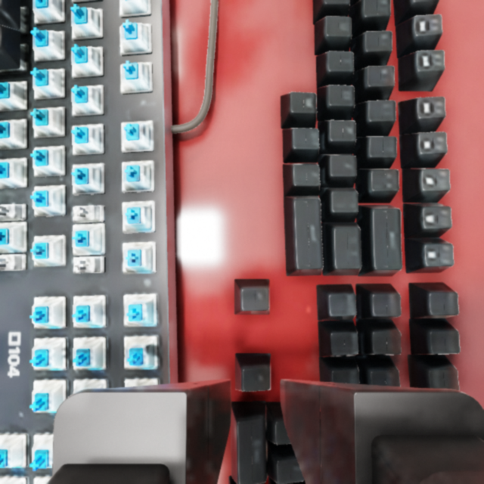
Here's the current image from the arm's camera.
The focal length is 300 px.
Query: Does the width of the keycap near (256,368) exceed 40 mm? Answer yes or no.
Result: no
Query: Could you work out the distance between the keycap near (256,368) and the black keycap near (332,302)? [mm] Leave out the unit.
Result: 49
